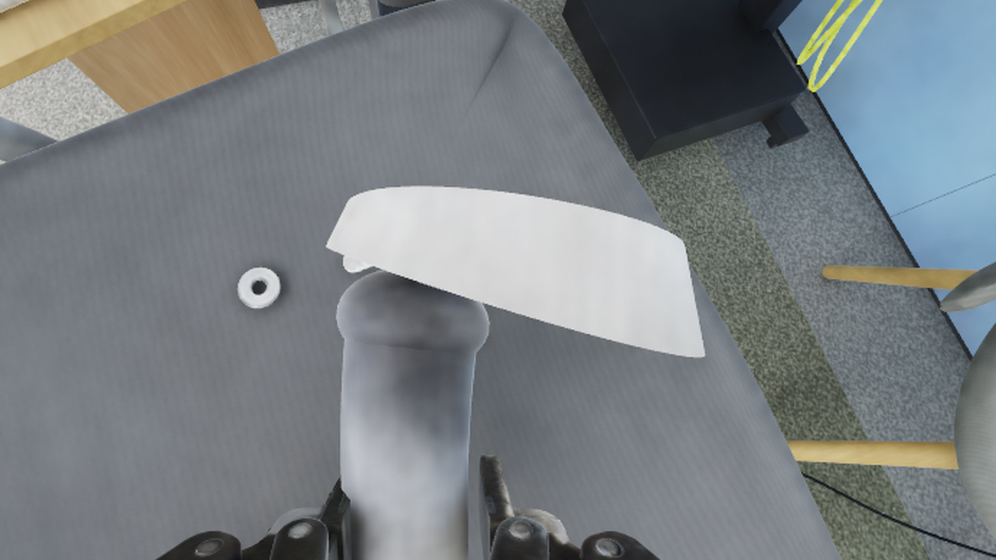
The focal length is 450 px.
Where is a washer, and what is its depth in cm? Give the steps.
Location: (263, 274)
Edge pixels: (238, 287), (281, 287)
Apparent span = 281 - 238 = 43 px
True span: about 1.9 cm
Depth = focal length * true span / apparent span = 450 * 1.9 / 43 = 19.9 cm
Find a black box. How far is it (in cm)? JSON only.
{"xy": [731, 66], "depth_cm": 93.7}
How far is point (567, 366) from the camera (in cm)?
22.2
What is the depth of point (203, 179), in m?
0.219
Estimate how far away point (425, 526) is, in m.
0.114
